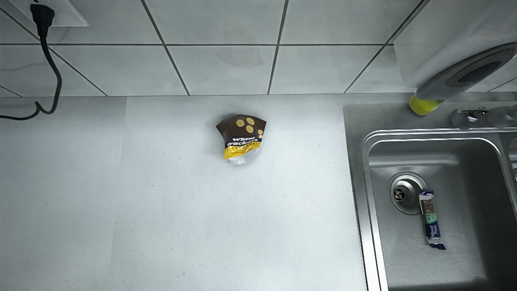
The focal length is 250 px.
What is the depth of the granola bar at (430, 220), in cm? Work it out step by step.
Real size ≈ 15.6 cm
Edge pixels: (424, 191), (437, 248)
Apparent size = √((437 − 424)² + (248 − 191)²) = 58 px
Distance = focal length × real size / apparent size = 250 × 15.6 / 58 = 67.2 cm
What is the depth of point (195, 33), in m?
0.410
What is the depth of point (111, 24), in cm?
38.4
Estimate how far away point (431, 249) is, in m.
0.692
